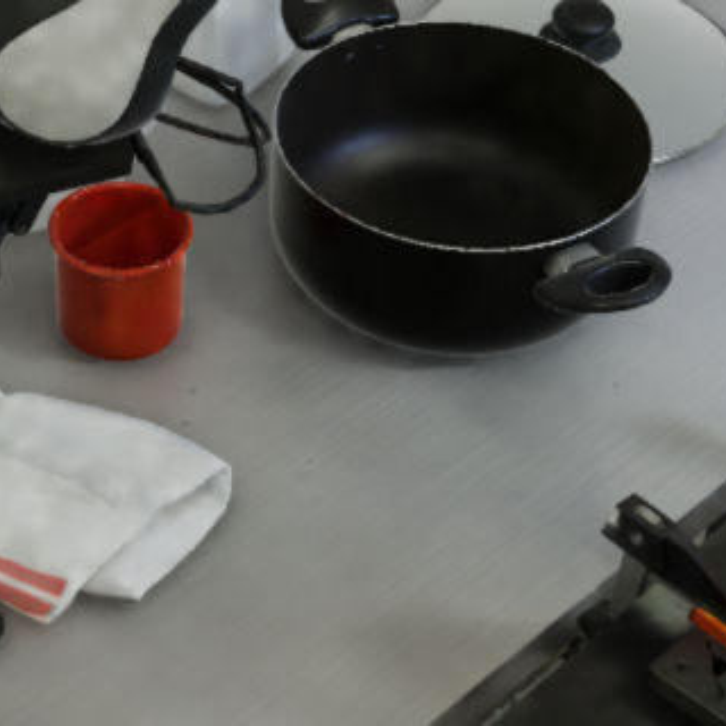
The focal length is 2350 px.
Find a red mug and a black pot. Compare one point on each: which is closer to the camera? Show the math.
Red mug: pixel (98, 280), depth ~ 143.5 cm
Black pot: pixel (493, 173), depth ~ 163.2 cm
Comparison: 143.5 < 163.2
Closer to the camera: red mug
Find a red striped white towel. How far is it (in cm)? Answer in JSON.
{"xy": [5, 527], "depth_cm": 134.1}
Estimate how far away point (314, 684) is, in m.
1.297
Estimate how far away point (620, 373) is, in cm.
149.3
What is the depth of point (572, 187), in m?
1.608
